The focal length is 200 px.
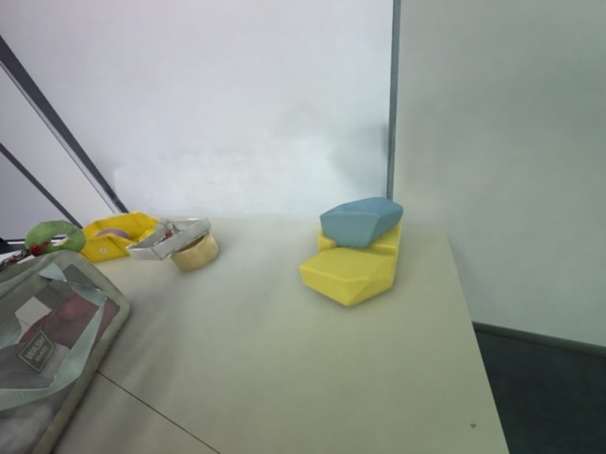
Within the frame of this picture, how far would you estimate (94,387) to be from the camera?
10.66 inches

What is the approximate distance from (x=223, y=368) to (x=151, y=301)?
0.230 meters

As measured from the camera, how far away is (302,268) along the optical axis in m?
0.291

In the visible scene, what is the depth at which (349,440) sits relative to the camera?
0.186 metres

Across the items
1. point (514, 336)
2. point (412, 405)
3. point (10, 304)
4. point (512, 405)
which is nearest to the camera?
point (412, 405)

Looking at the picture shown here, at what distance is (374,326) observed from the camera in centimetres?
26.6

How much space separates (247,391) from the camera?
23.4 centimetres

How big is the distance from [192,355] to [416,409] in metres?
0.279

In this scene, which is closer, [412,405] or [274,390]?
[412,405]

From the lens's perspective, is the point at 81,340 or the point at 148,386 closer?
the point at 81,340

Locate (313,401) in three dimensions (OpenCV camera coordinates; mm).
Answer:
(11, 187, 214)

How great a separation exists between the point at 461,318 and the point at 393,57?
0.502 m

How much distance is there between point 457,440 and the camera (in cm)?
17.4

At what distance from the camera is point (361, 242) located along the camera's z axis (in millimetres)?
298

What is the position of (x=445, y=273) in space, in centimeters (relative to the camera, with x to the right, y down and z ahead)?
(22.2, 7.3, 31.1)

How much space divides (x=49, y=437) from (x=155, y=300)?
0.187 m

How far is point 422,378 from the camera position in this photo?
8.38 inches
